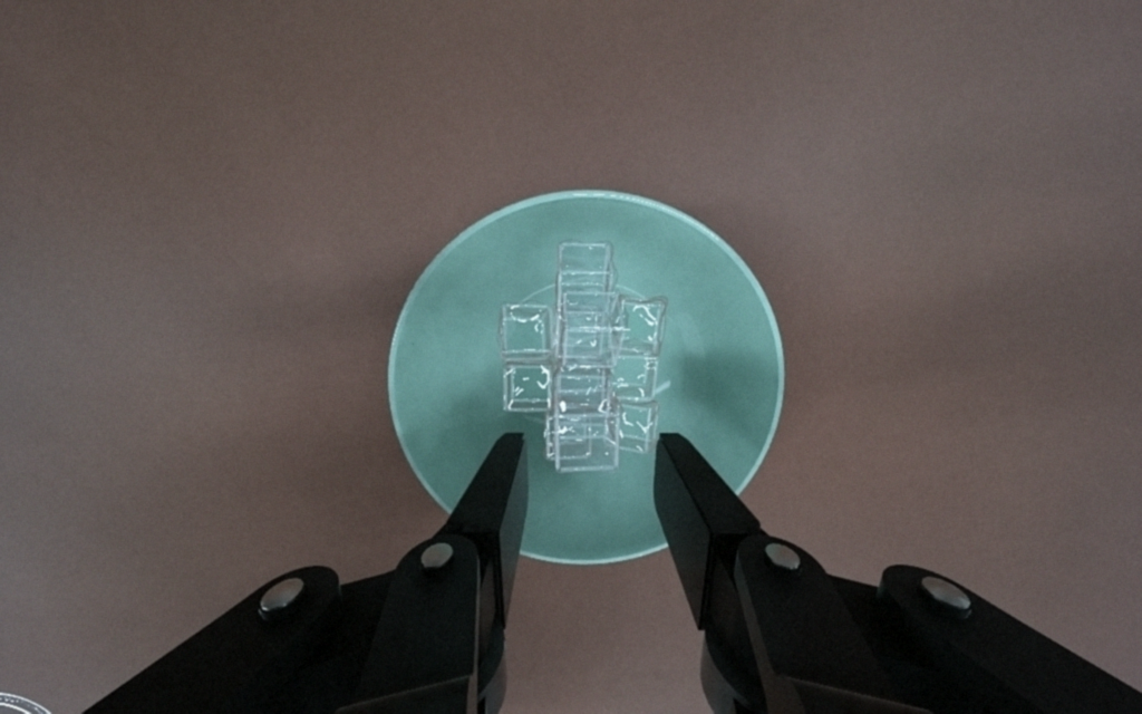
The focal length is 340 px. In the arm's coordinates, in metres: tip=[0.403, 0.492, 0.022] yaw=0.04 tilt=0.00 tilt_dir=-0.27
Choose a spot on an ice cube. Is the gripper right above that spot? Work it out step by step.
Ice cube: pixel (581, 315)
Going straight down, the gripper lands at: (589, 452)
Error right in the image: about -0.002 m
Error up in the image: about 0.041 m
Image right, in the arm's axes = (cos(yaw), sin(yaw)) = (cos(0.04), sin(0.04)) = (0.999, 0.040)
Image up, in the arm's axes = (-sin(yaw), cos(yaw)) = (-0.040, 0.999)
Move = error right * image right + error up * image up = -0.002 * (0.999, 0.040) + 0.041 * (-0.040, 0.999) = (-0.004, 0.041) m
Goal = tip + move = (0.403, 0.492) + (-0.004, 0.041) = (0.399, 0.533) m
Length of the move = sqrt((-0.004)^2 + 0.041^2) = 0.041 m
Lined up (within 0.02 m)? 0.041 >= 0.02, so no
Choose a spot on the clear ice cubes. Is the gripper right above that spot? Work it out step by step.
Clear ice cubes: pixel (598, 428)
Going straight down, the gripper lands at: (589, 452)
Error right in the image: about 0.002 m
Error up in the image: about 0.008 m
Image right, in the arm's axes = (cos(yaw), sin(yaw)) = (cos(0.04), sin(0.04)) = (0.999, 0.040)
Image up, in the arm's axes = (-sin(yaw), cos(yaw)) = (-0.040, 0.999)
Move = error right * image right + error up * image up = 0.002 * (0.999, 0.040) + 0.008 * (-0.040, 0.999) = (0.002, 0.008) m
Goal = tip + move = (0.403, 0.492) + (0.002, 0.008) = (0.405, 0.500) m
Length of the move = sqrt(0.002^2 + 0.008^2) = 0.008 m
Lined up (within 0.02 m)? 0.008 < 0.02, so yes
